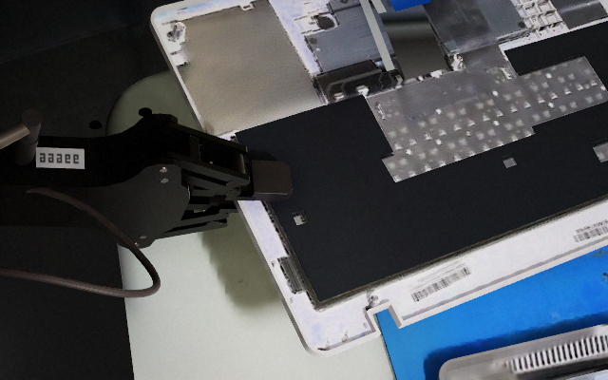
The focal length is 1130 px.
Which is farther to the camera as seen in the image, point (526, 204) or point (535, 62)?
point (535, 62)

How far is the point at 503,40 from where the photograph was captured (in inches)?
24.64

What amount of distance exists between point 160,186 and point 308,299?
0.286 ft

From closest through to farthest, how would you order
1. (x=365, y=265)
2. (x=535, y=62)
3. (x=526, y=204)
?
(x=365, y=265), (x=526, y=204), (x=535, y=62)

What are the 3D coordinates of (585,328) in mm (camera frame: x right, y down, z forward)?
(143, 70, 572)

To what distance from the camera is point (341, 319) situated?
1.719ft

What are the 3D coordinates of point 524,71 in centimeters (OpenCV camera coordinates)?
(12.1, -6.5, 61.9)

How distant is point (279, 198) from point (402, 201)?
65 mm

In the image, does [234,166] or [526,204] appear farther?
[526,204]

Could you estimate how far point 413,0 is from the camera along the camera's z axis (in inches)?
24.09

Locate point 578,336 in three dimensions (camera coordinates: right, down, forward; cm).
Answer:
(13.9, 7.5, 57.3)

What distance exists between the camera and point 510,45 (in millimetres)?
626

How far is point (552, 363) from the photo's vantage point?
575 mm

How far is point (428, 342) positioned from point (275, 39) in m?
0.176

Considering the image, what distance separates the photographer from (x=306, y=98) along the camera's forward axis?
22.70 inches

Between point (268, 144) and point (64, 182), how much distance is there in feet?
0.361

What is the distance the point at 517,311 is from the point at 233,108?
182mm

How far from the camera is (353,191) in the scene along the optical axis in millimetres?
557

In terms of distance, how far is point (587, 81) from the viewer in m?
0.627

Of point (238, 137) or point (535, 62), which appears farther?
point (535, 62)

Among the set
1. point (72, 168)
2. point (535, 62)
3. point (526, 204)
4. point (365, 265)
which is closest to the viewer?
point (72, 168)

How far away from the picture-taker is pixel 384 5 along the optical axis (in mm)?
613
